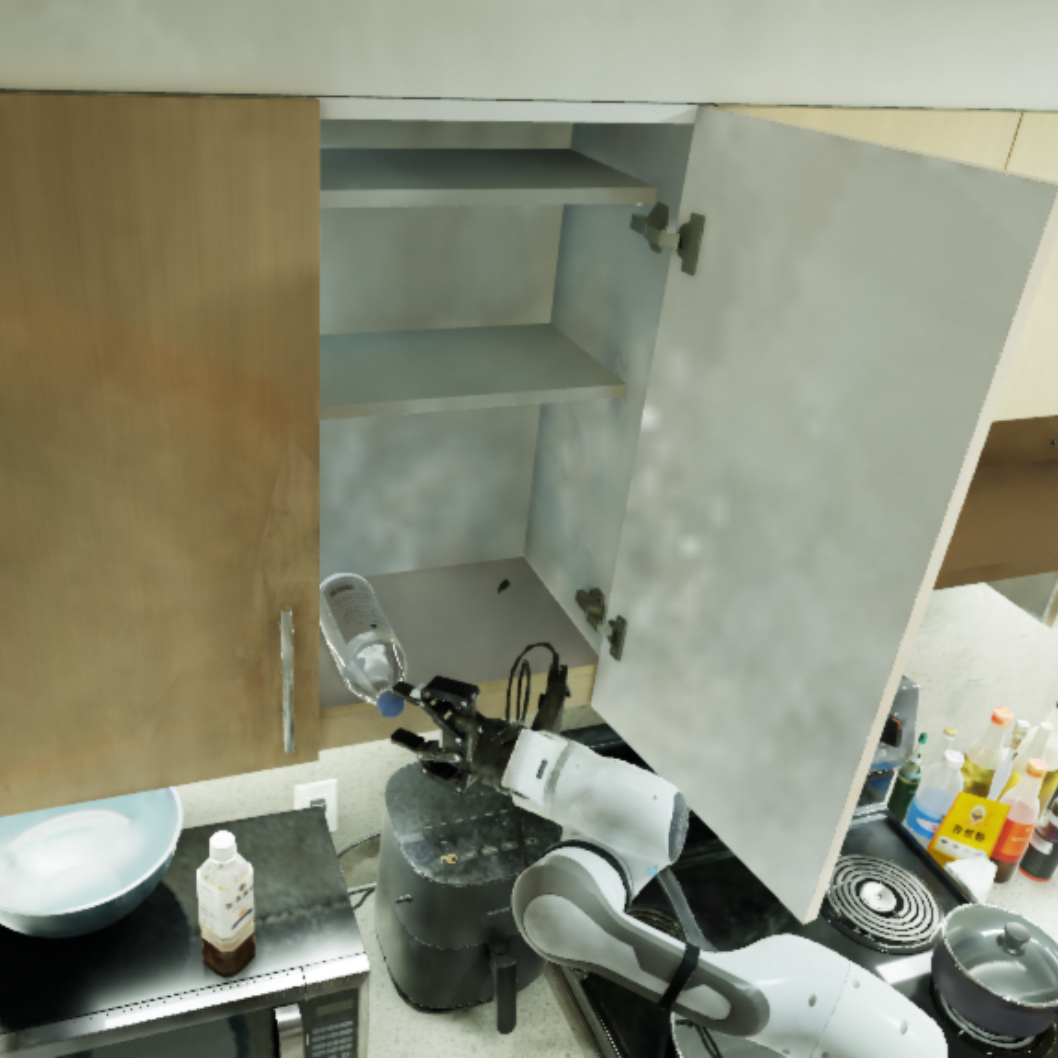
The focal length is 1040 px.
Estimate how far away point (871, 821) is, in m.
2.003
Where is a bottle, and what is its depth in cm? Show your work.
Pixel: (232, 950)
Edge pixels: (198, 916), (253, 914)
Size in pixels = √((253 - 198)² + (916 - 914)²) = 55 px
Real size ≈ 6.9 cm
Distance = focal length · real size / size in pixels = 1040 · 6.9 / 55 = 130.5 cm
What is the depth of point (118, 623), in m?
1.106
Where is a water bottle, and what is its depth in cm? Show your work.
Pixel: (368, 636)
Edge pixels: (330, 651), (389, 623)
Size in pixels = √((389 - 330)² + (651 - 623)²) = 65 px
Real size ≈ 8.2 cm
Distance = focal length · real size / size in pixels = 1040 · 8.2 / 65 = 131.2 cm
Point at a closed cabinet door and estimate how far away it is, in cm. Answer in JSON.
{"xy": [129, 548], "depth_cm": 106.7}
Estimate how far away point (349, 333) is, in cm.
135.4
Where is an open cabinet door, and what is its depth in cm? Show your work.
Pixel: (754, 493)
Edge pixels: (731, 850), (887, 143)
Size in pixels = √((887 - 731)² + (850 - 143)²) = 724 px
Real size ≈ 76.0 cm
Distance = focal length · real size / size in pixels = 1040 · 76.0 / 724 = 109.2 cm
